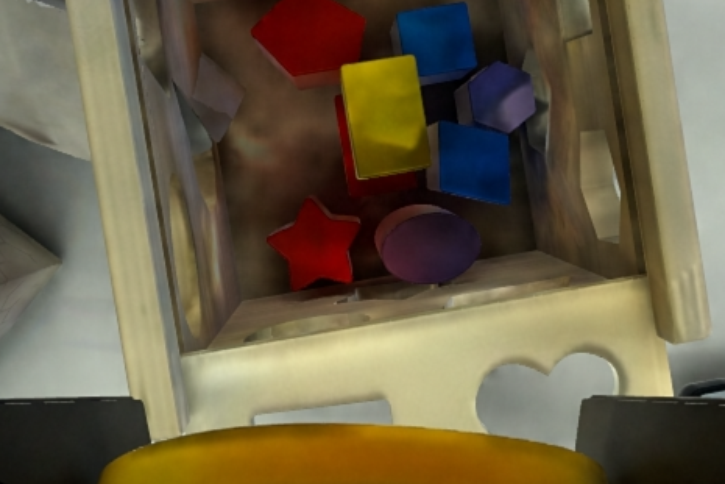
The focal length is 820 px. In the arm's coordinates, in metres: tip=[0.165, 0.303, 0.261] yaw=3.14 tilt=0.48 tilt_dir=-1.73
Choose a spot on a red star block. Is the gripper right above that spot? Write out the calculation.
Red star block: pixel (314, 258)
Where the gripper would land: (344, 275)
Error right in the image ≈ -0.011 m
Error up in the image ≈ 0.007 m
Image right, in the arm's axes = (cos(yaw), sin(yaw)) = (cos(3.14), sin(3.14)) = (-1.000, 0.002)
Image up, in the arm's axes = (-sin(yaw), cos(yaw)) = (-0.002, -1.000)
Move = error right × image right + error up × image up = -0.011 × (-1.000, 0.002) + 0.007 × (-0.002, -1.000) = (0.011, -0.007) m
Target = tip + move = (0.165, 0.303) + (0.011, -0.007) = (0.176, 0.296) m
Distance to move = √(0.011² + (-0.007)²) = 0.013 m
Lined up (within 0.02 m)? 0.013 < 0.02, so yes
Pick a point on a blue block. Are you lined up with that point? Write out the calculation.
Blue block: pixel (479, 177)
Where the gripper would land: (344, 275)
Error right in the image ≈ 0.047 m
Error up in the image ≈ 0.035 m
Image right, in the arm's axes = (cos(yaw), sin(yaw)) = (cos(3.14), sin(3.14)) = (-1.000, 0.002)
Image up, in the arm's axes = (-sin(yaw), cos(yaw)) = (-0.002, -1.000)
Move = error right × image right + error up × image up = 0.047 × (-1.000, 0.002) + 0.035 × (-0.002, -1.000) = (-0.047, -0.035) m
Target = tip + move = (0.165, 0.303) + (-0.047, -0.035) = (0.118, 0.268) m
Distance to move = √((-0.047)² + (-0.035)²) = 0.059 m
Lined up (within 0.02 m)? 0.059 ≥ 0.02, so no
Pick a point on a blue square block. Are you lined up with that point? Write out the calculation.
Blue square block: pixel (434, 47)
Where the gripper would land: (344, 275)
Error right in the image ≈ 0.032 m
Error up in the image ≈ 0.081 m
Image right, in the arm's axes = (cos(yaw), sin(yaw)) = (cos(3.14), sin(3.14)) = (-1.000, 0.002)
Image up, in the arm's axes = (-sin(yaw), cos(yaw)) = (-0.002, -1.000)
Move = error right × image right + error up × image up = 0.032 × (-1.000, 0.002) + 0.081 × (-0.002, -1.000) = (-0.032, -0.081) m
Target = tip + move = (0.165, 0.303) + (-0.032, -0.081) = (0.133, 0.222) m
Distance to move = √((-0.032)² + (-0.081)²) = 0.087 m
Lined up (within 0.02 m)? 0.087 ≥ 0.02, so no
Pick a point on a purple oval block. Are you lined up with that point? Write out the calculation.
Purple oval block: pixel (434, 234)
Where the gripper would land: (344, 275)
Error right in the image ≈ 0.030 m
Error up in the image ≈ 0.016 m
Image right, in the arm's axes = (cos(yaw), sin(yaw)) = (cos(3.14), sin(3.14)) = (-1.000, 0.002)
Image up, in the arm's axes = (-sin(yaw), cos(yaw)) = (-0.002, -1.000)
Move = error right × image right + error up × image up = 0.030 × (-1.000, 0.002) + 0.016 × (-0.002, -1.000) = (-0.030, -0.016) m
Target = tip + move = (0.165, 0.303) + (-0.030, -0.016) = (0.135, 0.287) m
Distance to move = √((-0.030)² + (-0.016)²) = 0.034 m
Lined up (within 0.02 m)? 0.034 ≥ 0.02, so no
